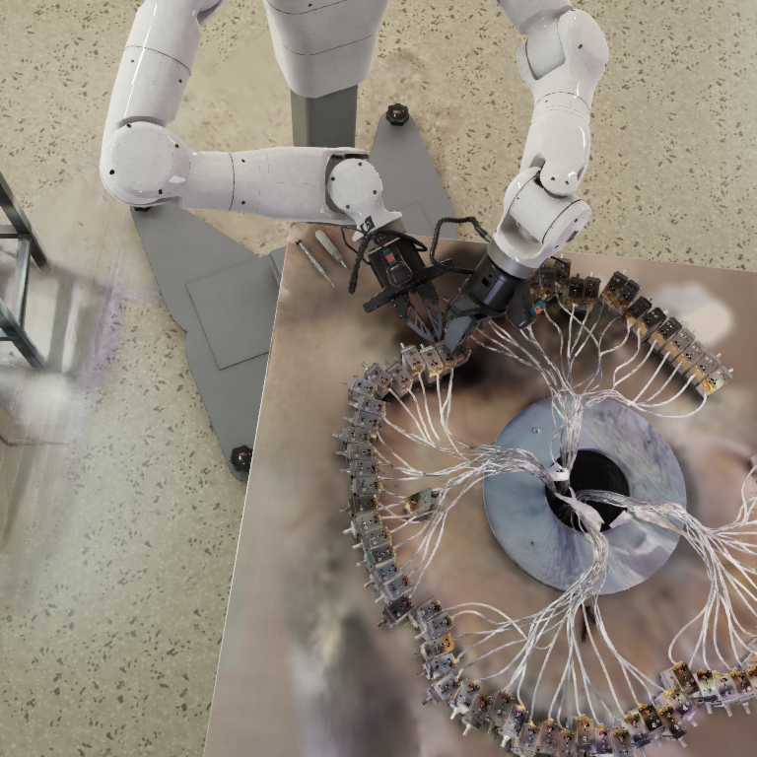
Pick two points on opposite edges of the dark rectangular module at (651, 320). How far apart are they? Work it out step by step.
Real size ≈ 6.4 cm
Edge pixels: (633, 337), (662, 311)
Apparent size = √((662 - 633)² + (337 - 311)²) = 39 px
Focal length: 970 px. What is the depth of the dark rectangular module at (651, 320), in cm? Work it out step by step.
Depth = focal length · real size / apparent size = 970 · 6.4 / 39 = 159.2 cm
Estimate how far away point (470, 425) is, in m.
1.487
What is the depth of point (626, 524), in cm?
143.1
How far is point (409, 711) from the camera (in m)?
1.339
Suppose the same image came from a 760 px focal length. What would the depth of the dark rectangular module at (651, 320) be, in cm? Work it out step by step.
Depth = focal length · real size / apparent size = 760 · 6.4 / 39 = 124.7 cm
